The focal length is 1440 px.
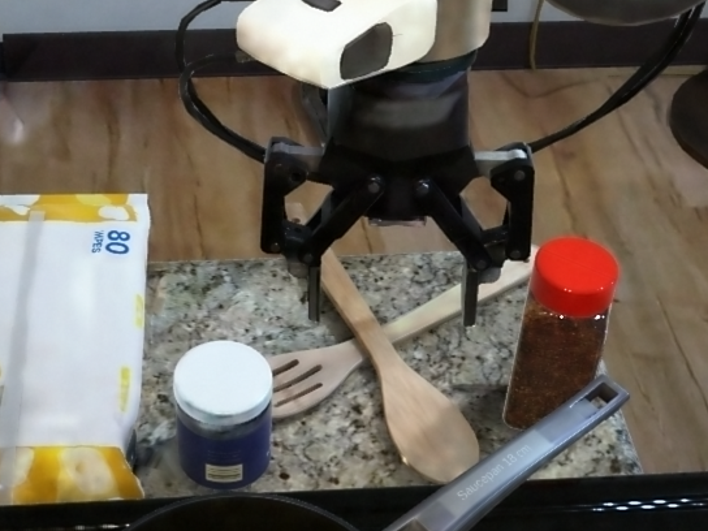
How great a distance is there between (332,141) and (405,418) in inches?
13.38

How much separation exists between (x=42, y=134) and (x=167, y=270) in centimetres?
155.1

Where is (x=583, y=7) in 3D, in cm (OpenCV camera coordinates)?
(9.5, -10.6, 59.5)

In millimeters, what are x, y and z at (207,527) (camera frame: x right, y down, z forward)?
(-78, 140, 775)

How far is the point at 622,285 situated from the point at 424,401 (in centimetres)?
143.4

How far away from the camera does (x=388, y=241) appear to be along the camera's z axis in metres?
2.466

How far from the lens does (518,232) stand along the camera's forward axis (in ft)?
2.522

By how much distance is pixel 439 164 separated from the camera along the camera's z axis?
2.462ft

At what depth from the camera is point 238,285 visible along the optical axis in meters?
1.138

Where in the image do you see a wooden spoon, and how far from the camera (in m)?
(411, 423), 1.031 m

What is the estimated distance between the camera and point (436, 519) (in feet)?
2.561

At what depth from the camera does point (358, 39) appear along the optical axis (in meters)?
0.652

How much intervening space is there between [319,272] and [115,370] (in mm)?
262

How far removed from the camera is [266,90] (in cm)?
276.2

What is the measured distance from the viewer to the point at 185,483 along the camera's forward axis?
99.2cm
